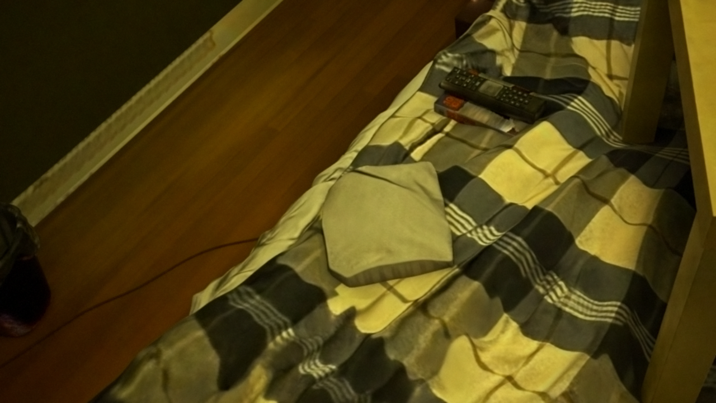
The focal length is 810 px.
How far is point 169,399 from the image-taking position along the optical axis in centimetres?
108.7

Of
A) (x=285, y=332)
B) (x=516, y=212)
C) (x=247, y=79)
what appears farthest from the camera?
(x=247, y=79)

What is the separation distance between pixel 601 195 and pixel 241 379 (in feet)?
1.935

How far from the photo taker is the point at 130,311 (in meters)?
2.079

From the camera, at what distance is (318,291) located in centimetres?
116.9

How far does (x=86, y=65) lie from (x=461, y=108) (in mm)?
1345

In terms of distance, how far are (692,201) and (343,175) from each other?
1.792 ft

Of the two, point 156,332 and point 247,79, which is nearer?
point 156,332

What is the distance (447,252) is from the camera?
1.176 m

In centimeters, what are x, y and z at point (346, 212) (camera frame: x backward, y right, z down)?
(-124.0, -1.8, 1.7)

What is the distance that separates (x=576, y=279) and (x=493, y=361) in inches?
6.97

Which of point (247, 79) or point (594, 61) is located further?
point (247, 79)

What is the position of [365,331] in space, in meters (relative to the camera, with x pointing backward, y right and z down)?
(-1.140, 0.011, 0.182)

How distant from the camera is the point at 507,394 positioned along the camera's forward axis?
105.8 centimetres

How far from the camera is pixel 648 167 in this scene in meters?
1.248

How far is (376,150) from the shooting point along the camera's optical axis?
54.42 inches

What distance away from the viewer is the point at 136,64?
97.11 inches

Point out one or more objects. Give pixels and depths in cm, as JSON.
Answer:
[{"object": "folded cloth", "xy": [358, 232], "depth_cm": 120.2}, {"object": "black remote control", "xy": [497, 93], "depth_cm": 136.7}, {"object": "book", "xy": [493, 118], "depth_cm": 137.0}]
